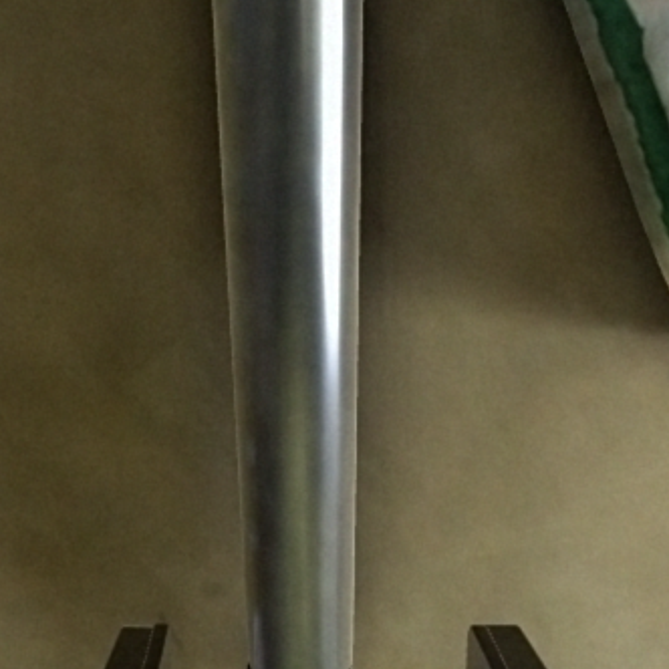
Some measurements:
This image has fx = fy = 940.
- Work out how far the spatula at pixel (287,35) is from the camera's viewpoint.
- 11.3 centimetres.
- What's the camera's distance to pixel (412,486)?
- 16.4 centimetres.
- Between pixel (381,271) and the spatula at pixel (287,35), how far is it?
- 4.5 centimetres.
